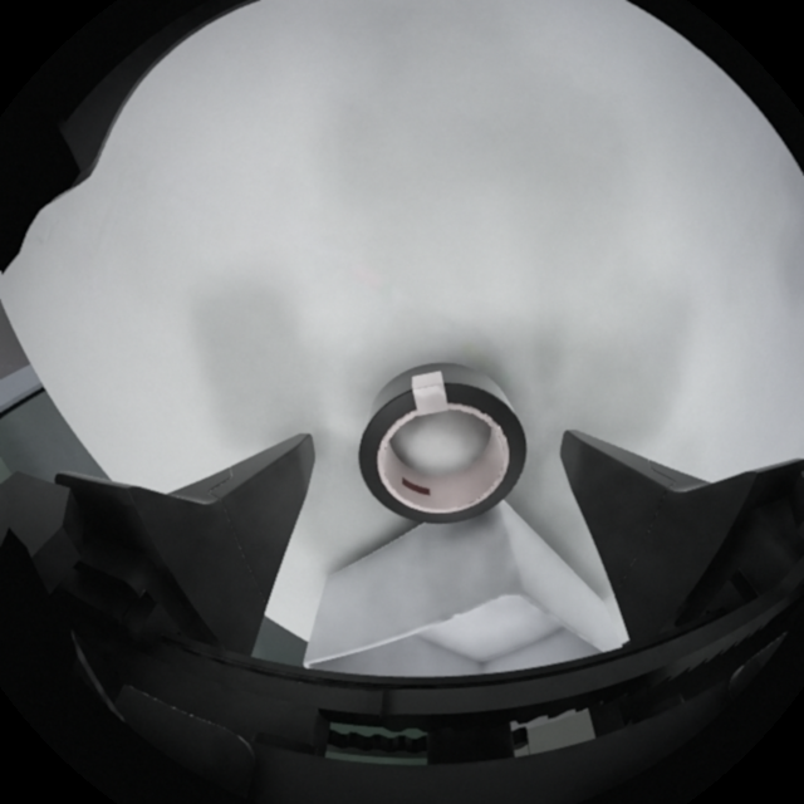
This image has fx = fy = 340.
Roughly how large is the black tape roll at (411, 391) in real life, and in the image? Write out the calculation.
Actual size: about 5.2 cm
Edges: (364, 482), (512, 408)
Size in pixels = sqrt((512 - 364)^2 + (482 - 408)^2) = 165 px
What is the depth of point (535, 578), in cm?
9.9
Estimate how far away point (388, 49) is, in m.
0.068
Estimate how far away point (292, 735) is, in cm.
2.7
